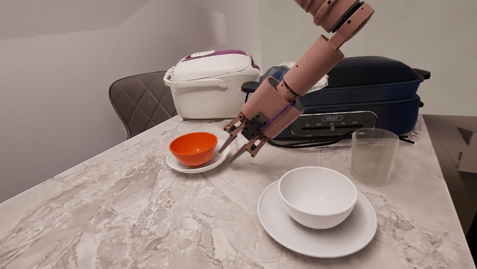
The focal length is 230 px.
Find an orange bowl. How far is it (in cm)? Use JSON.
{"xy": [196, 145], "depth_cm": 59.6}
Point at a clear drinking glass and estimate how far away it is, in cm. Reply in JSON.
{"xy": [378, 165], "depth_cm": 40.2}
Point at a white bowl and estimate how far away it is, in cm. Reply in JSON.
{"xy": [320, 191], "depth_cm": 39.3}
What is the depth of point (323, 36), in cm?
34.5
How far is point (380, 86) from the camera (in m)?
0.511
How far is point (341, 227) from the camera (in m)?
0.342
